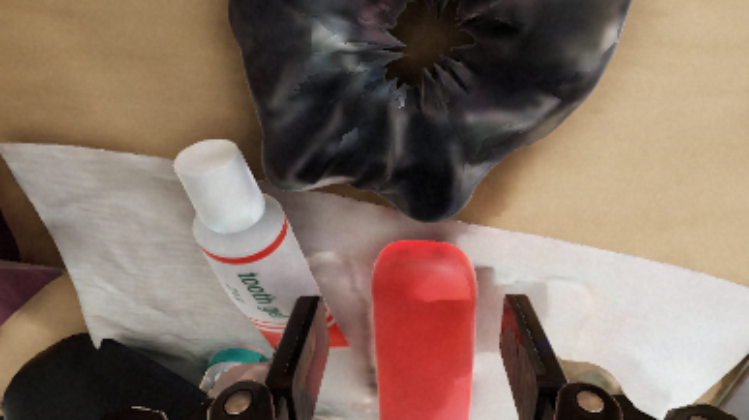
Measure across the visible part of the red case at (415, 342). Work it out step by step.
Physical span ≈ 3.7 cm
Opposite edges: (374, 342), (474, 342)
Span in the image = 474 − 374 = 100 px
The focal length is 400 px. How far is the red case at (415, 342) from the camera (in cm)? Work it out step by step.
Depth = focal length × physical span / span in the image = 400 × 3.7 / 100 = 14.8 cm
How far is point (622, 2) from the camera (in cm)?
8.1
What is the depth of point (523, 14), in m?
0.081
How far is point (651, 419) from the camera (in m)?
0.081
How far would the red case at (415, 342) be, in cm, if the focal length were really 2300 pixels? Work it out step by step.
Depth = focal length × physical span / span in the image = 2300 × 3.7 / 100 = 85.1 cm
